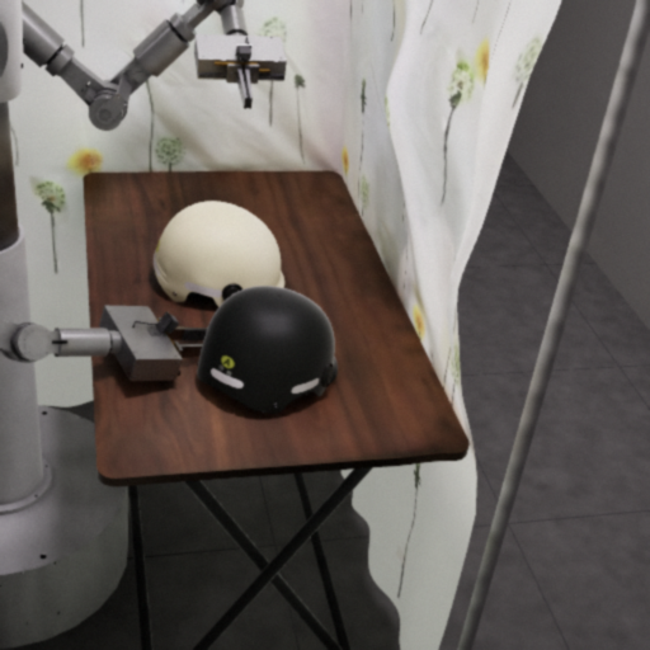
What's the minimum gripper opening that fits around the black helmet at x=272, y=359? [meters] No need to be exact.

0.2 m

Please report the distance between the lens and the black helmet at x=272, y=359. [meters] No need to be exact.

1.6 m

